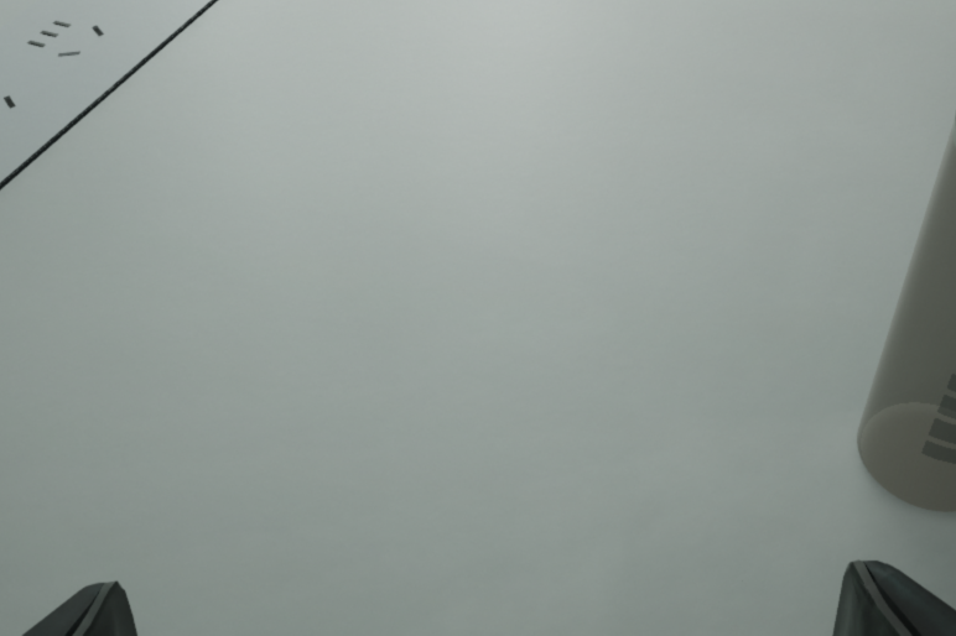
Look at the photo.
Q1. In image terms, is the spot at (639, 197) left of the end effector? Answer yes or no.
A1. no

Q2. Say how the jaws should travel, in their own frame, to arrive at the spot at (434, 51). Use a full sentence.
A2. Move 0.3 in to the left, 0.8 in down and 10.3 in forward.

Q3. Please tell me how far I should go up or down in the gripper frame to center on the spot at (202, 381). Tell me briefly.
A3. Move 2.5 in down.

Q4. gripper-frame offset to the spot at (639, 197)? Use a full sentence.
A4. You'd move 1.8 in to the right, 1.5 in down and 7.4 in forward.

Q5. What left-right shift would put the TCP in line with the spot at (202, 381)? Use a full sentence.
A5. In the left-right direction, the spot at (202, 381) is displaced from the claw by 2.4 in to the left.

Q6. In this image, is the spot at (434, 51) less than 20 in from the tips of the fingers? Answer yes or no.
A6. yes

